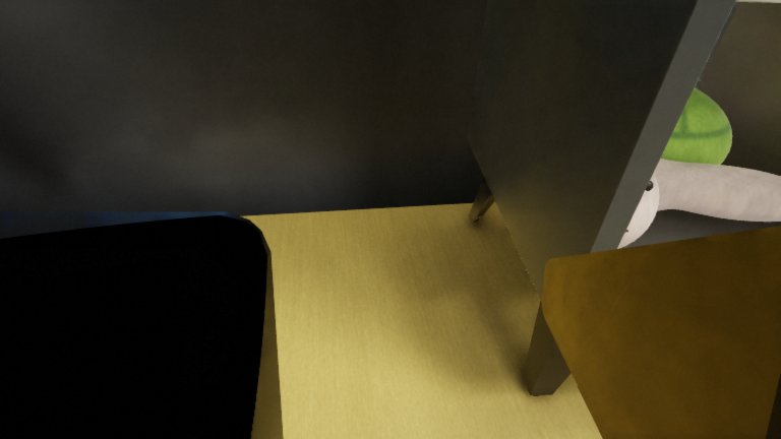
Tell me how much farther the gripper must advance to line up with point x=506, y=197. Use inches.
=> ~10.6 inches.
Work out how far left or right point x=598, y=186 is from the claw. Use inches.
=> 4.8 inches right.
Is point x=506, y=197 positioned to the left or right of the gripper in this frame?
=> Right.
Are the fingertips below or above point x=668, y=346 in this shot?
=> Above.
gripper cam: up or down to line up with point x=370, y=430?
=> Down.
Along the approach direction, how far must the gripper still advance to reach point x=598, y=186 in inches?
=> ~4.9 inches.
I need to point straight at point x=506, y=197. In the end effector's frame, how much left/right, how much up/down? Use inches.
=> 4.5 inches right, 0.8 inches down.
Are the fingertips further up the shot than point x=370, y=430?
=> Yes.
